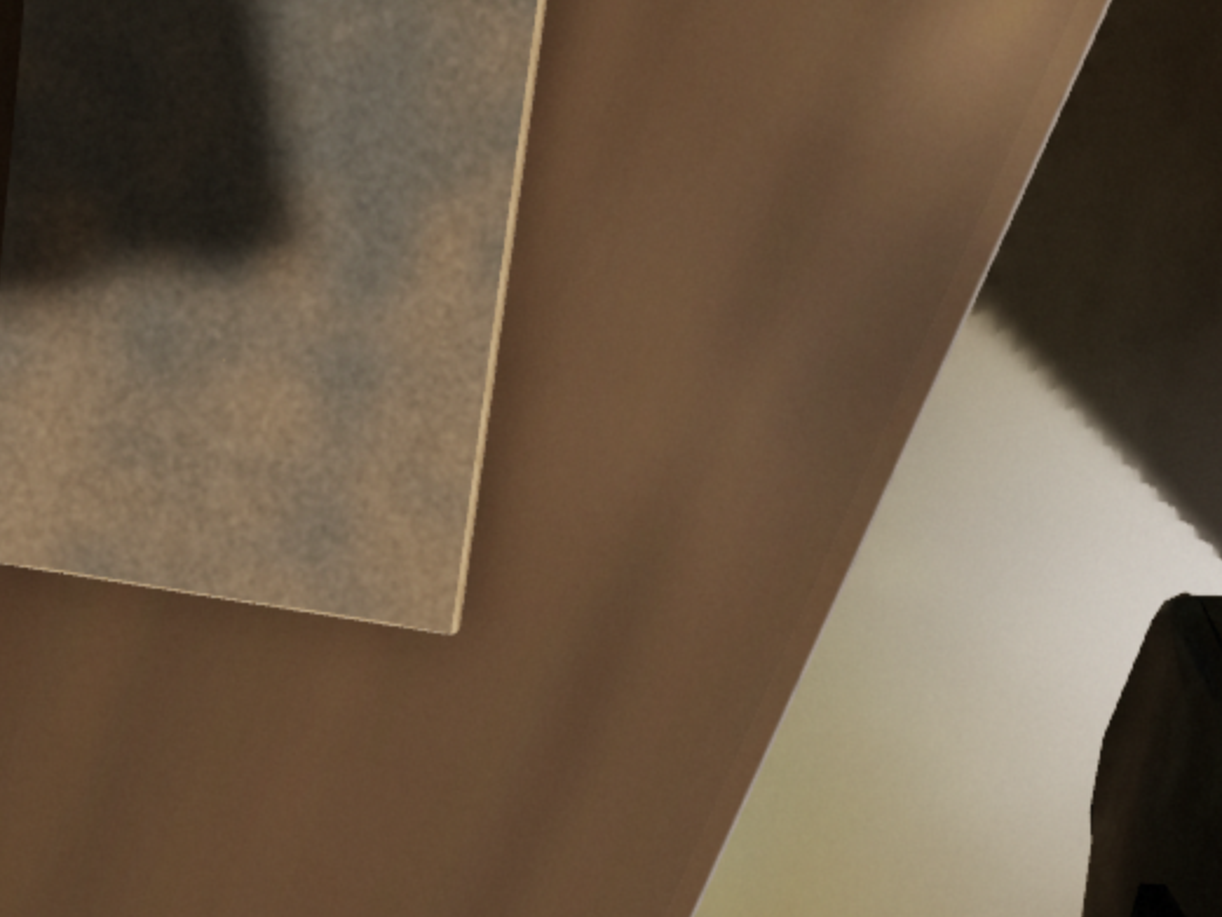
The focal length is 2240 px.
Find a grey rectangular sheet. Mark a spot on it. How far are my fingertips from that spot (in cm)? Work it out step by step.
Where the fingertips would meet: pixel (223, 709), depth ≈ 10.1 cm
Grey rectangular sheet: pixel (355, 118), depth ≈ 27.1 cm
Ahead = object depth - fingertip depth = 27.1 - 10.1 = 17.0 cm
Right of the fingertips ≈ 1.0 cm
Down from the fingertips ≈ -5.2 cm
Total distance = sqrt(ahead^2 + right^2 + down^2) = sqrt(17.0^2 + 1.0^2 + (-5.2)^2) = 17.8 cm
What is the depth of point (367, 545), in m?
0.281
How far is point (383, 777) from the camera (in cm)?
29.0
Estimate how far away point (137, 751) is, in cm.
29.5
